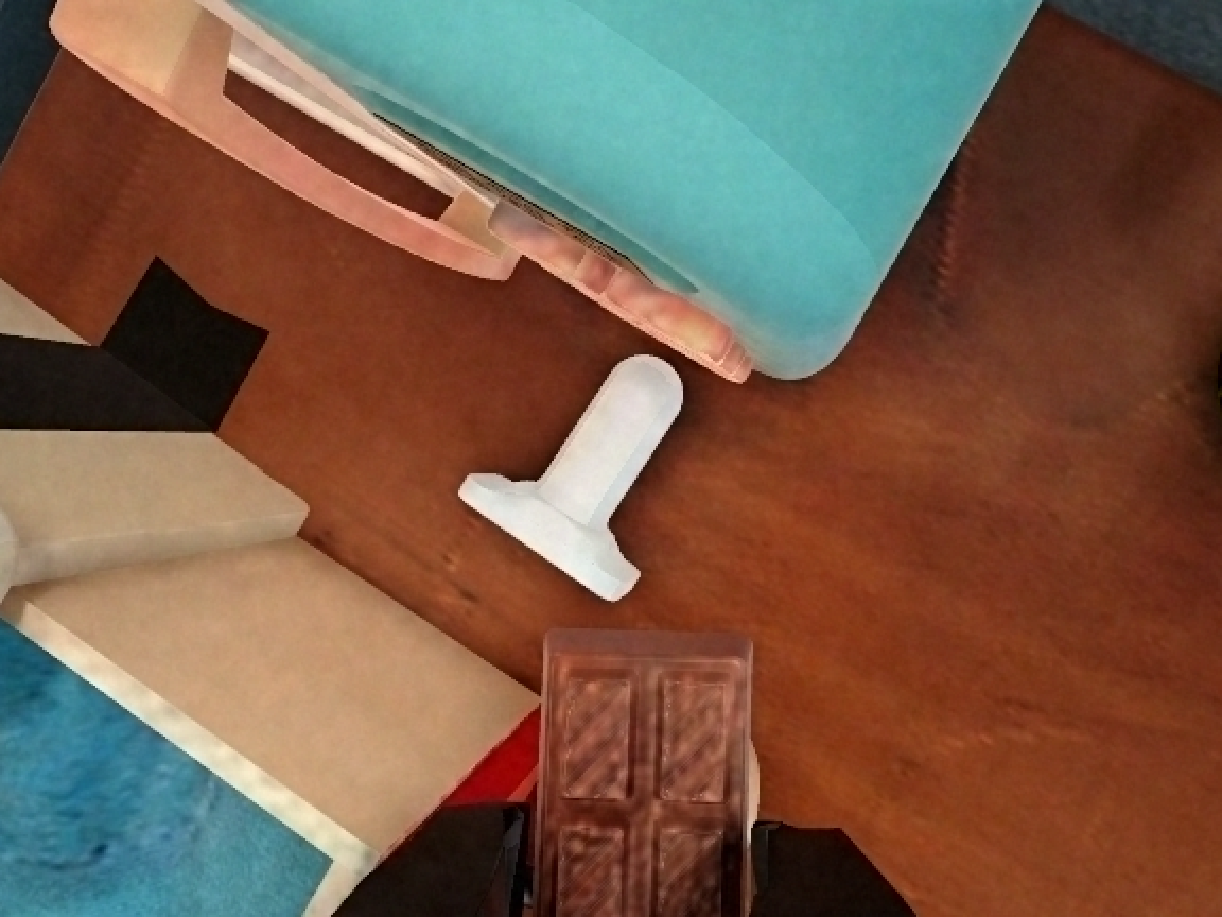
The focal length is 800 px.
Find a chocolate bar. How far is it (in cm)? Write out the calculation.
Location: (658, 724)
Opposite edges: (539, 771), (748, 777)
Size in the image = √((748 − 539)² + (777 − 771)²) = 209 px
Actual size ≈ 2.9 cm
Distance = focal length × actual size ÷ size in the image = 800 × 2.9 ÷ 209 = 11.1 cm
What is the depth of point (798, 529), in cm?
20.5
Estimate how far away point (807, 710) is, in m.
0.205
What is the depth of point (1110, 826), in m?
0.194
